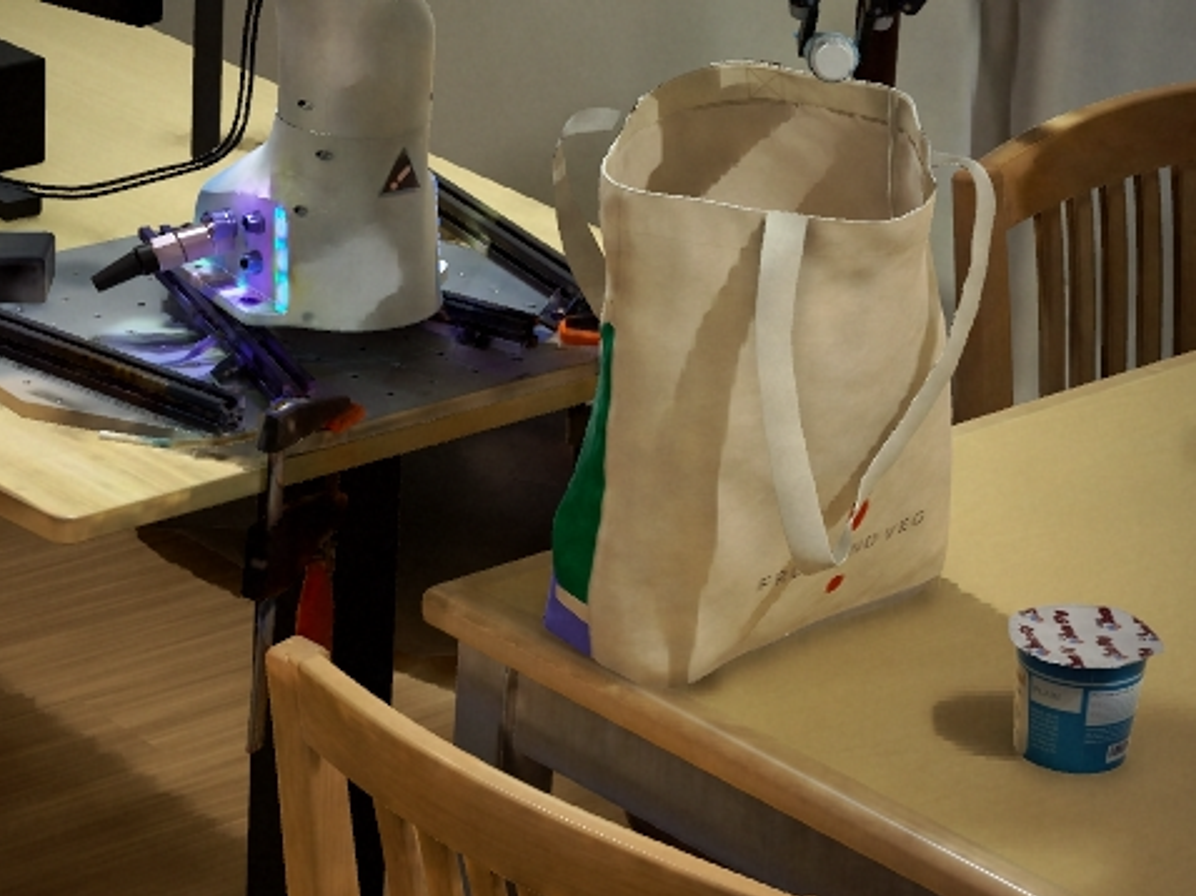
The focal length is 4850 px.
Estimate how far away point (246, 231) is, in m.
3.468
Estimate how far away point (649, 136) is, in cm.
326.8
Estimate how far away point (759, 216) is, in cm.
306.8
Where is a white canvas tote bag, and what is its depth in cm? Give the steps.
Position in the image: (714, 321)
Endpoints: (764, 648), (777, 62)
Size in the image = sqrt((777 - 764)^2 + (648 - 62)^2) = 586 px
Real size ≈ 40.4 cm
Distance from the camera = focal length * real size / size in the image = 4850 * 40.4 / 586 = 334.4 cm
